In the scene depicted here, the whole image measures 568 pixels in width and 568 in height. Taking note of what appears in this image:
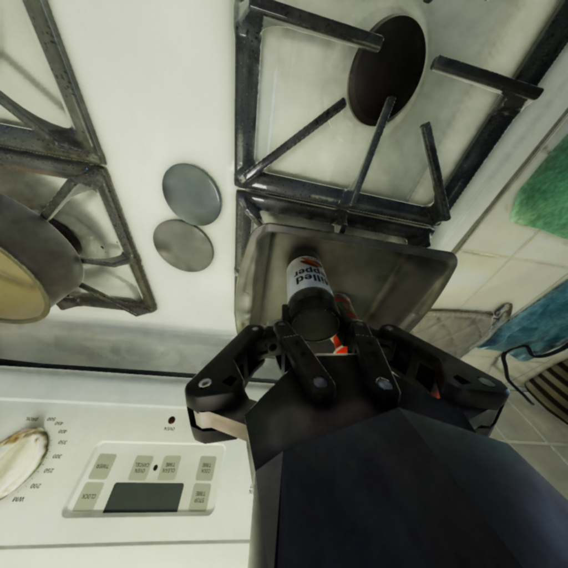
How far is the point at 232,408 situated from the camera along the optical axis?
0.071 m

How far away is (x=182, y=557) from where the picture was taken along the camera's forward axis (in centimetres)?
16.1

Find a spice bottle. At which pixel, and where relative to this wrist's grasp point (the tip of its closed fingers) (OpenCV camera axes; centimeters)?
(302, 274), offset (-0.8, -3.8, -0.3)

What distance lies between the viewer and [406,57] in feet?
0.490

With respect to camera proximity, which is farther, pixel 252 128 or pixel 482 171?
pixel 482 171

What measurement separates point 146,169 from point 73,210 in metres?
0.155

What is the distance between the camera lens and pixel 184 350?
1.104 ft

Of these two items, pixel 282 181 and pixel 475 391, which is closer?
pixel 475 391

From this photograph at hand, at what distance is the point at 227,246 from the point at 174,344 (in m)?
0.242

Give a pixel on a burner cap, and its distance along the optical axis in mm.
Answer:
(181, 250), 243 mm

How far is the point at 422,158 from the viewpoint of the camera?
0.210m

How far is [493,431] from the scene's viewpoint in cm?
38.6

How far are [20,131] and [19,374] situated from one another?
281 mm

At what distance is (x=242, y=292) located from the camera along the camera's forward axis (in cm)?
19.6

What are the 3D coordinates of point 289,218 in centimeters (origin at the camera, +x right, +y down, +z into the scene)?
(0.9, -9.6, 25.2)

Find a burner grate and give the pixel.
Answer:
[251,173]

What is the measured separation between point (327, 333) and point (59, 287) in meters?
0.313

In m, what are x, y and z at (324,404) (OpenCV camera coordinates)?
(0.015, 0.045, 0.064)

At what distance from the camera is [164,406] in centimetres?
22.1
